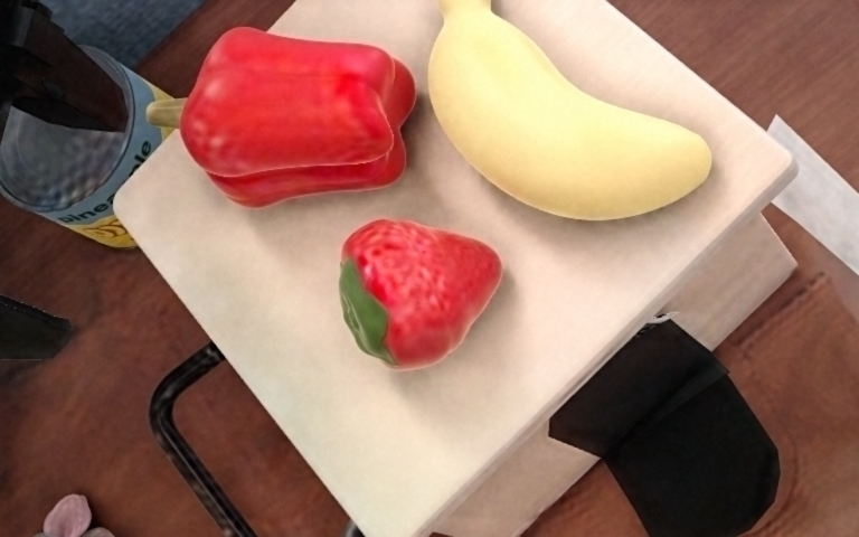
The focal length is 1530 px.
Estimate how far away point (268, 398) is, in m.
0.434
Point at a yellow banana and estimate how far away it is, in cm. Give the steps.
Position in the image: (625, 163)
Edges: (431, 53), (665, 204)
Size in the image = √((665 − 431)² + (204 − 53)²) = 278 px
True size ≈ 7.6 cm
Distance = focal length × true size / size in the image = 1530 × 7.6 / 278 = 41.8 cm
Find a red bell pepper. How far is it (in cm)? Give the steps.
Position in the image: (309, 141)
Edges: (151, 103), (402, 140)
Size in the image = √((402 − 151)² + (140 − 103)²) = 254 px
True size ≈ 7.4 cm
Distance = focal length × true size / size in the image = 1530 × 7.4 / 254 = 44.6 cm
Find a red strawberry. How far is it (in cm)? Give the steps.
Position in the image: (407, 280)
Edges: (394, 370), (430, 227)
Size in the image = √((430 − 394)² + (370 − 227)²) = 147 px
True size ≈ 3.8 cm
Distance = focal length × true size / size in the image = 1530 × 3.8 / 147 = 39.6 cm
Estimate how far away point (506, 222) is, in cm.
42.0
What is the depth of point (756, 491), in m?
0.476
